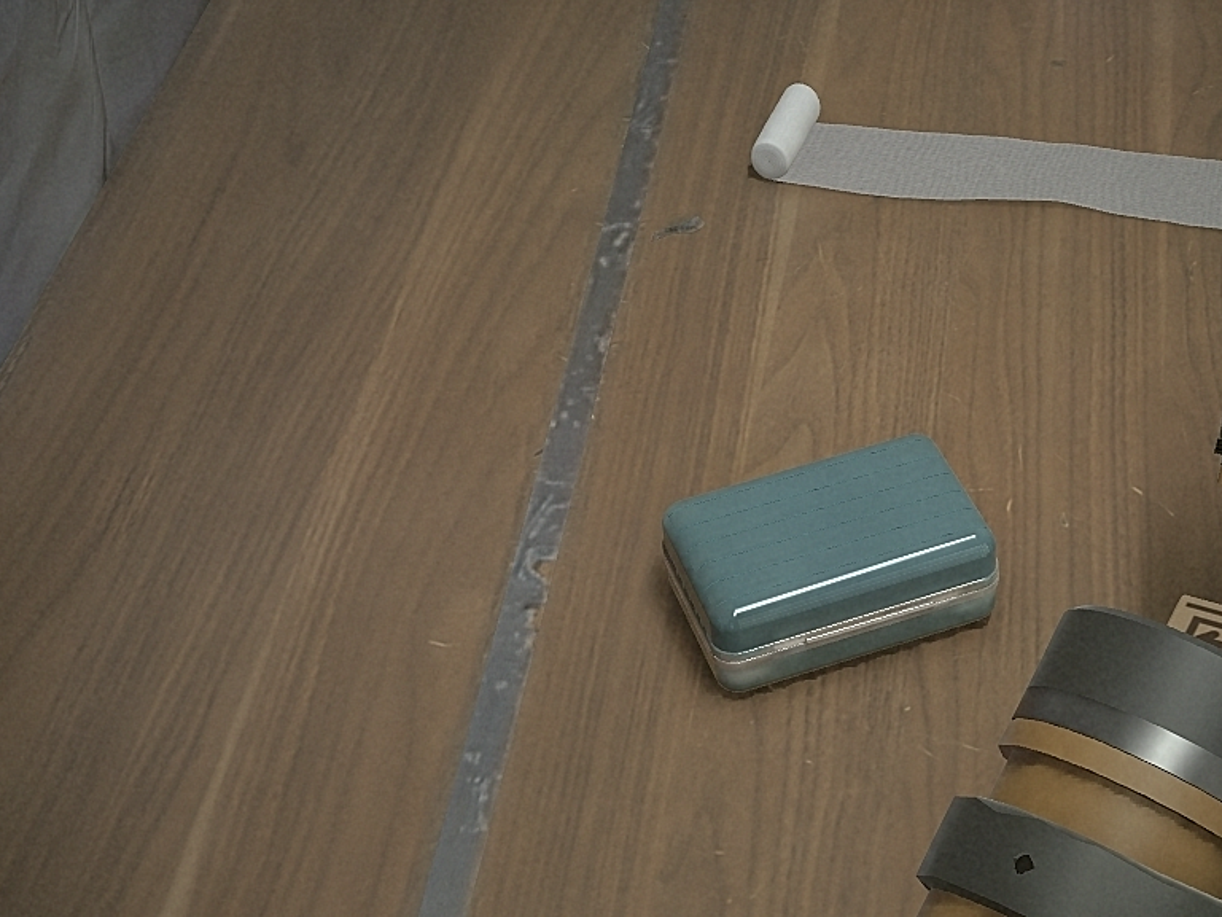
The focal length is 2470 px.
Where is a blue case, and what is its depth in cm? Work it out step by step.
Pixel: (834, 550)
Endpoints: (681, 605), (981, 514)
Span in the image = √((981 - 681)² + (605 - 514)²) = 313 px
Physical span ≈ 12.0 cm
Depth = focal length × physical span / span in the image = 2470 × 12.0 / 313 = 94.7 cm
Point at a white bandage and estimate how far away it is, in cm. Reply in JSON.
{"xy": [1133, 190], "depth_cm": 117.0}
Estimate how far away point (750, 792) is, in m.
0.91
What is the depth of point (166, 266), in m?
1.18
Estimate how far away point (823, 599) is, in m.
0.93
